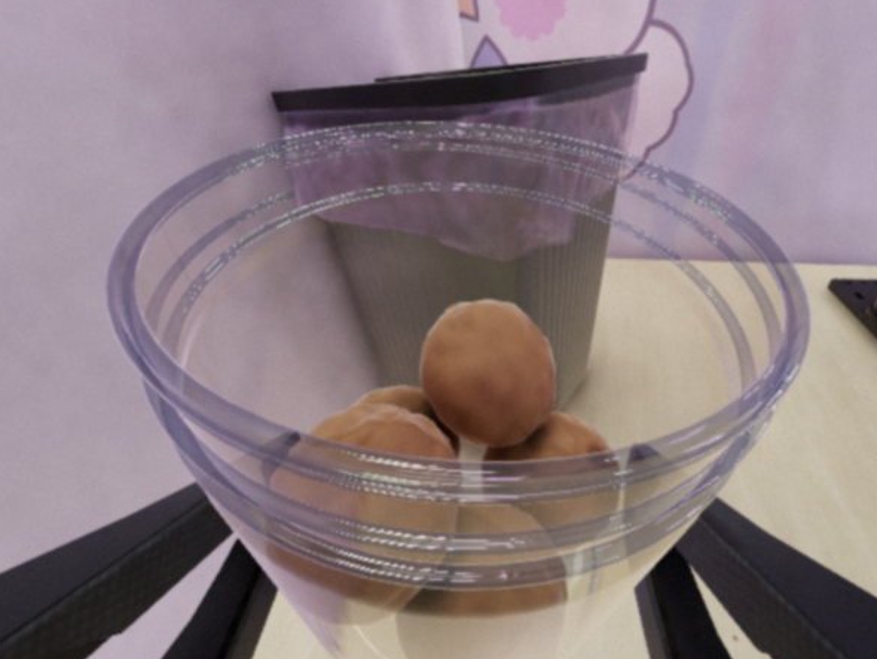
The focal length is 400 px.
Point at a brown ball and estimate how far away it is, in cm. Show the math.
Location: (480, 374)
Opposite edges: (487, 299), (487, 445)
Size in the image = 445 - 299 = 146 px
True size ≈ 3.5 cm
Depth = focal length * true size / size in the image = 400 * 3.5 / 146 = 9.6 cm
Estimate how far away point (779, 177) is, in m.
0.560
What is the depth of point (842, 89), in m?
0.496
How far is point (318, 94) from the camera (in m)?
0.216
